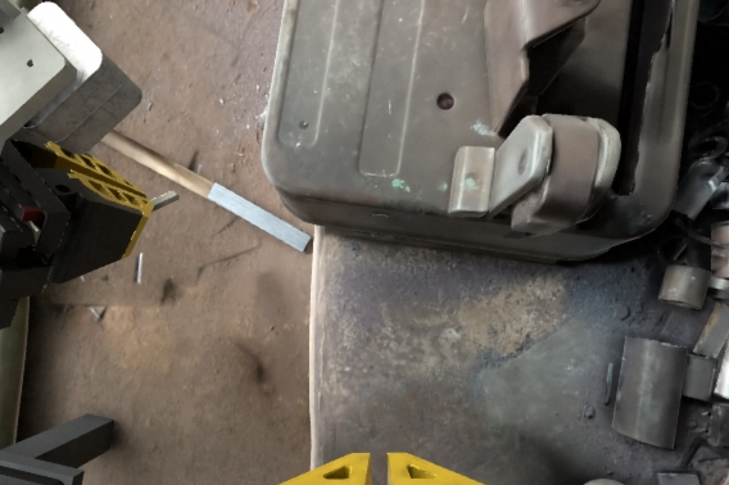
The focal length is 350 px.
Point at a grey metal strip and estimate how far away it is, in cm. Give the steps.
Location: (239, 208)
Edge pixels: (211, 189), (307, 244)
Apparent size = √((307 − 211)² + (244 − 189)²) = 111 px
Physical size ≈ 15.3 cm
Depth = focal length × physical size / apparent size = 350 × 15.3 / 111 = 48.2 cm
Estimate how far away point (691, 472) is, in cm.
26.8
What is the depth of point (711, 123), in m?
0.270
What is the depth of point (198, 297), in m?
0.470
